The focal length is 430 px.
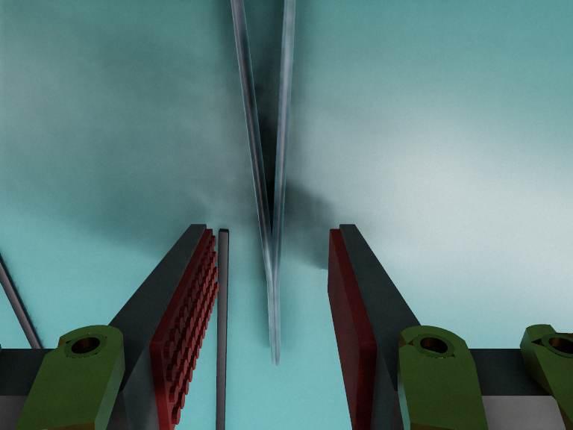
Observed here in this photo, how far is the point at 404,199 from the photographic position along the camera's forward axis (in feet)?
0.44

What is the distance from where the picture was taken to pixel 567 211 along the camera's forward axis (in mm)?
136

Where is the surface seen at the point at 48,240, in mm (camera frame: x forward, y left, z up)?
(140, 78, -8)

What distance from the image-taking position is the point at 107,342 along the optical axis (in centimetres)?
6.6

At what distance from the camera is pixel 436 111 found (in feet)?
0.41

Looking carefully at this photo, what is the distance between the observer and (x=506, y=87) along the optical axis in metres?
0.12

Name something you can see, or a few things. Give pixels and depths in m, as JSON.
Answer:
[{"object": "dark grey strip", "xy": [221, 363], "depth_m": 0.153}, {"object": "metal tweezers", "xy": [243, 59], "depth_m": 0.110}]

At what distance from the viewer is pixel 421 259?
0.14m

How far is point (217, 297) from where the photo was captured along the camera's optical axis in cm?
14.5

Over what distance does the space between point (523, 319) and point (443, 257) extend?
0.04m

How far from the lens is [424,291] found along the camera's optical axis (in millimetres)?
146

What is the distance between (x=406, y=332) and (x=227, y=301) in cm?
8.9

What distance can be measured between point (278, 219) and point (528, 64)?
0.274 ft

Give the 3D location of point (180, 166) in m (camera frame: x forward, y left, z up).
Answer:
(0.131, 0.032, 0.015)

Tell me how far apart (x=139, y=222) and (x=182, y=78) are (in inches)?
1.87

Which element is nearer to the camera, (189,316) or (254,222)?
(189,316)

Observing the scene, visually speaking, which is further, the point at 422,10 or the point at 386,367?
the point at 422,10

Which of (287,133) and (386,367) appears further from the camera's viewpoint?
(287,133)
